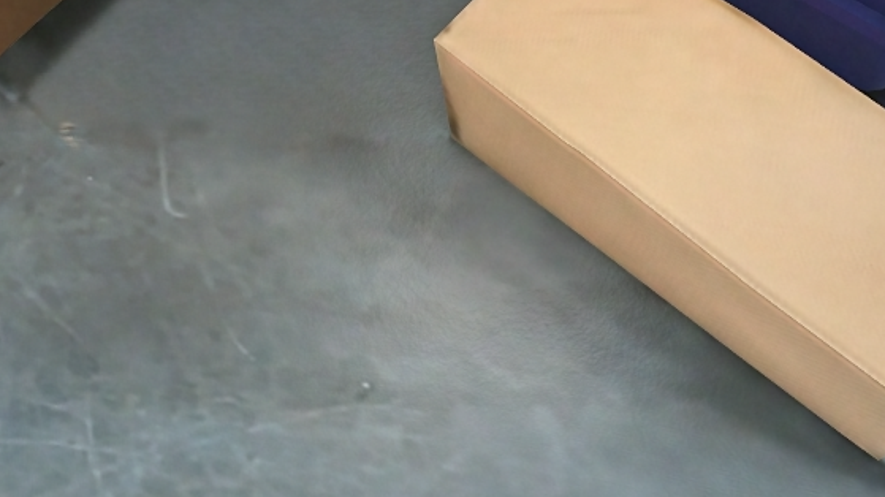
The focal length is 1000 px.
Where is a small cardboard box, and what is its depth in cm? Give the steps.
Position in the image: (881, 230)
Opposite edges: (653, 291), (811, 59)
Size in pixels = √((811 - 653)² + (291 - 59)²) = 281 px
Physical size ≈ 10.0 cm
Depth = focal length × physical size / size in pixels = 1000 × 10.0 / 281 = 35.6 cm
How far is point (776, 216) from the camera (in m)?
0.328
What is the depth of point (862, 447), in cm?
37.8
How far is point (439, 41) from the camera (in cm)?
34.8
